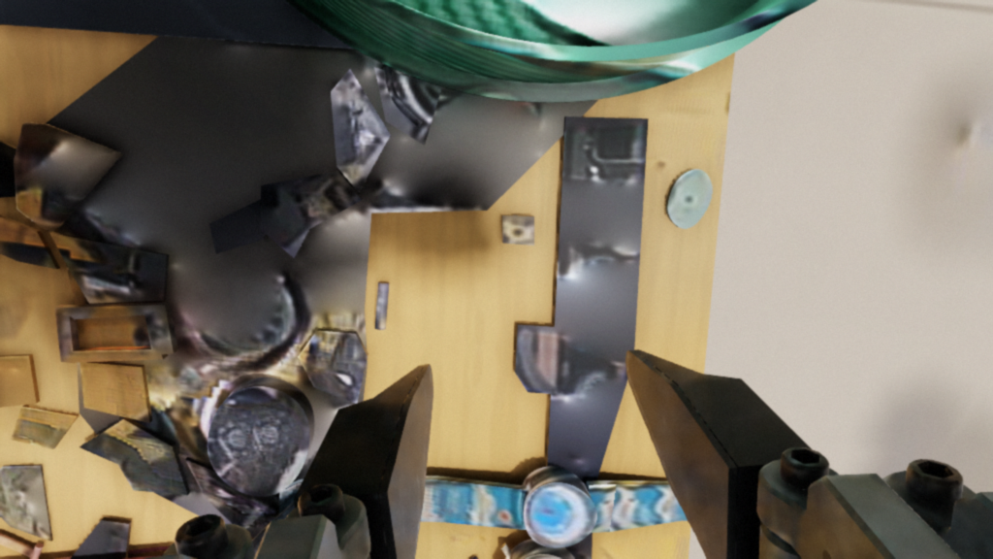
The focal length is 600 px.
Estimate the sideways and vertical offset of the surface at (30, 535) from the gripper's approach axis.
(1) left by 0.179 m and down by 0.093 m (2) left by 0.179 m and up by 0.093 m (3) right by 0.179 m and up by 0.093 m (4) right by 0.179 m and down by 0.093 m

1

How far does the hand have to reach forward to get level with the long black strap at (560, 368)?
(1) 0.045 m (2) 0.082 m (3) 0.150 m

2

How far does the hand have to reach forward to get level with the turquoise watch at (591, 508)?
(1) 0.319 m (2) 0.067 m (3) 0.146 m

2

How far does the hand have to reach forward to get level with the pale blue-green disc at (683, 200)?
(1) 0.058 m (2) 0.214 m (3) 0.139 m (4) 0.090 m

4

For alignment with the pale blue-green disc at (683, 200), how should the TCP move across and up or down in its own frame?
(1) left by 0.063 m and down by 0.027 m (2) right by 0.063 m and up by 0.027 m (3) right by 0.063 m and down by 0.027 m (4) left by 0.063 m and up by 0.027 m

2

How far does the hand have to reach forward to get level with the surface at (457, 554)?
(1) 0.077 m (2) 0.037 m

1

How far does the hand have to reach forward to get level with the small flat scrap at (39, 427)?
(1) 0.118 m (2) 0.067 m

2

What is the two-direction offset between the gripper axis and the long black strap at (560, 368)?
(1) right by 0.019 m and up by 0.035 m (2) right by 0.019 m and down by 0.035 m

2

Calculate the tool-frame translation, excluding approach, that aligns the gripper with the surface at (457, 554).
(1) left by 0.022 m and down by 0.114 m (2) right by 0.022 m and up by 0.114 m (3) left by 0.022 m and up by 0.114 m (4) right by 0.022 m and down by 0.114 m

1

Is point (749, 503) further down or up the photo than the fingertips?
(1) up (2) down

2

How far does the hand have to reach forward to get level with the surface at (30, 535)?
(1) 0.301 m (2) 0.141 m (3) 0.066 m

3

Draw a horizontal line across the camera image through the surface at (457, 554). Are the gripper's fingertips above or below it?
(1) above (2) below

1

